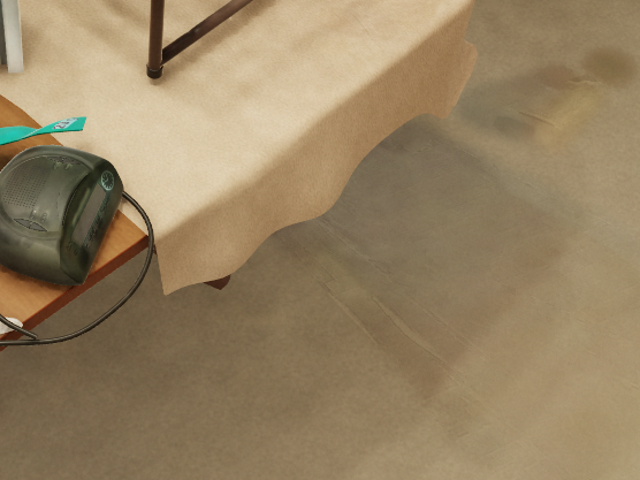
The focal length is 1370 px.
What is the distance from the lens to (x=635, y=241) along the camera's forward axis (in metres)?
2.317

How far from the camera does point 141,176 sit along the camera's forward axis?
1323 millimetres

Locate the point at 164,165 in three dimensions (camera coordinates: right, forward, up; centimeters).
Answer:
(-15.3, 133.6, 7.3)

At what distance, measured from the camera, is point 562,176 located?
7.825ft

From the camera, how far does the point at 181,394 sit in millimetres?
2036

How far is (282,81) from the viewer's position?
4.661 feet

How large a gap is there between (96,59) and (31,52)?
0.219 feet

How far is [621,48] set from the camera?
8.524 ft

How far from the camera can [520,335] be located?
2.173m

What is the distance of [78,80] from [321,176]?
271 millimetres

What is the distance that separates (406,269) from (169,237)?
966 mm

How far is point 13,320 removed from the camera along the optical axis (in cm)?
120.3

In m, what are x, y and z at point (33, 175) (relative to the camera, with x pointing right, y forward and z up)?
(-0.261, 1.242, 0.059)

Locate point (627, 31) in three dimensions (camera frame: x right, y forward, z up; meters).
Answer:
(0.588, 2.629, 0.399)

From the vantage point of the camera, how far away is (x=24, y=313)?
3.991 ft
